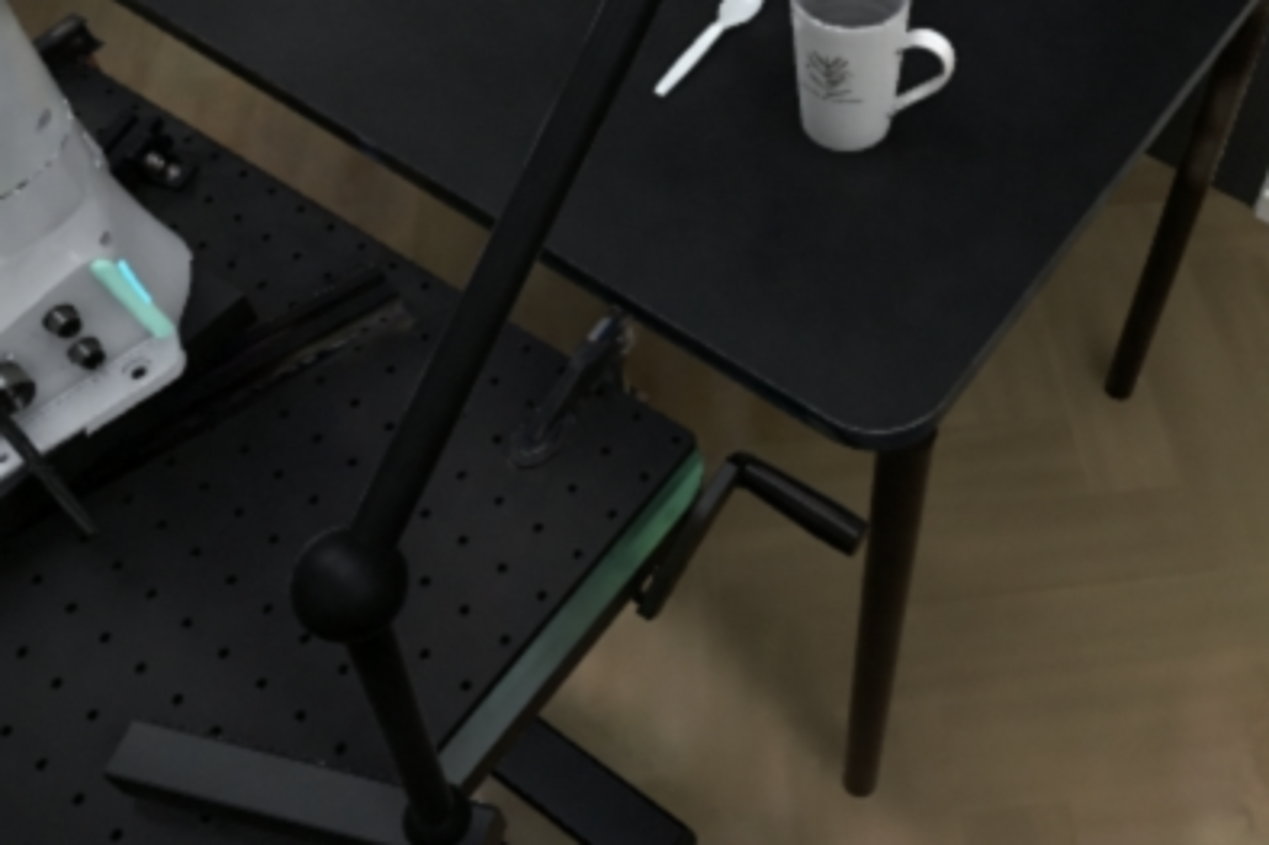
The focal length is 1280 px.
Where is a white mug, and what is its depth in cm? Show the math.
Position in the image: (865, 69)
Edge pixels: (796, 57), (947, 43)
Size in the image = √((947 − 796)² + (57 − 43)²) = 152 px
True size ≈ 10.8 cm
Depth = focal length × true size / size in the image = 1280 × 10.8 / 152 = 90.9 cm
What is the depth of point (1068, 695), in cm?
146.3
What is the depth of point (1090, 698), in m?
1.46
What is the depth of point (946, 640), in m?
1.50
